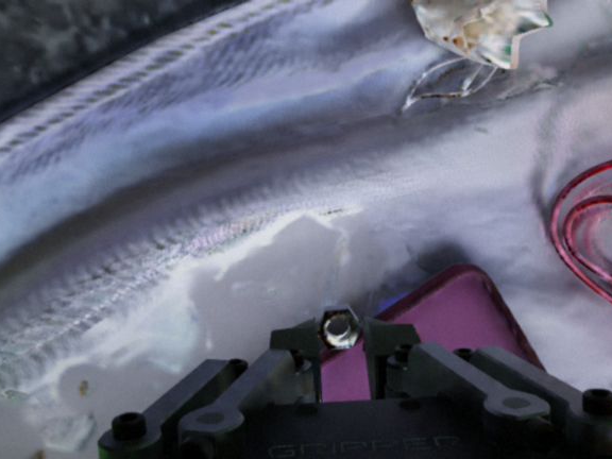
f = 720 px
Input: Compute the depth of the hex nut at <337, 343> in camera coordinates. [millimeters]
Output: From where the picture was taken, the hex nut at <337, 343> is about 229 mm away.
Input: Is it more than 200 mm from the camera to the crumpled scrap at <495, 41>? (Y/N)
Output: Y
Input: how far between the crumpled scrap at <495, 41> and the hex nut at <337, 343>
[millimeters]
Output: In the real scene, the crumpled scrap at <495, 41> and the hex nut at <337, 343> are separated by 119 mm, point to point.
Input: From this vantage point, how far off is the surface at <71, 89> in millimeters?
Output: The range from the camera to the surface at <71, 89> is 257 mm.
Input: How far does the surface at <396, 318> lie from the point of view of this shot in millimeters?
Output: Measured from the camera, the surface at <396, 318> is 275 mm away.
